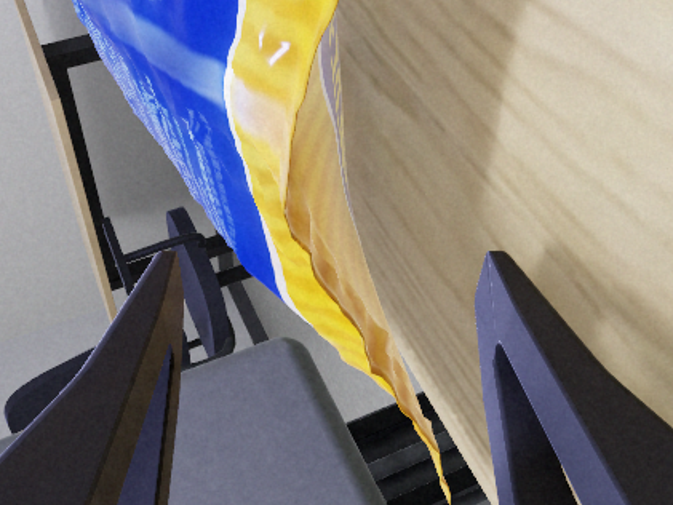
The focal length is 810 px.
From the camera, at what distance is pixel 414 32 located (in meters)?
0.161

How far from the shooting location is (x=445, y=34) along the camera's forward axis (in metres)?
0.151

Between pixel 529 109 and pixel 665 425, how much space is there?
5.7cm

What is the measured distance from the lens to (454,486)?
2.142 ft

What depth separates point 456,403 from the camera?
205 millimetres

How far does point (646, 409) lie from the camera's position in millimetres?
101

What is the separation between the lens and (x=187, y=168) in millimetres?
191

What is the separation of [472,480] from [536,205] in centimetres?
55.1

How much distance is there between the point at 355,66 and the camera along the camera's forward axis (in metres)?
0.194

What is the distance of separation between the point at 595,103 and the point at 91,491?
86 millimetres

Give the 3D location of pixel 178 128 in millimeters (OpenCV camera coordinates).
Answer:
(-36, -28, 180)

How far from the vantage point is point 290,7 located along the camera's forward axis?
124mm

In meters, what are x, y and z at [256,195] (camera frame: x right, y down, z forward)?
(-0.016, -0.012, 0.162)

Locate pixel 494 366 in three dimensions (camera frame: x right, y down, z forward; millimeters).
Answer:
(25, 18, 133)

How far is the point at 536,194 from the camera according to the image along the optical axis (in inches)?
5.57
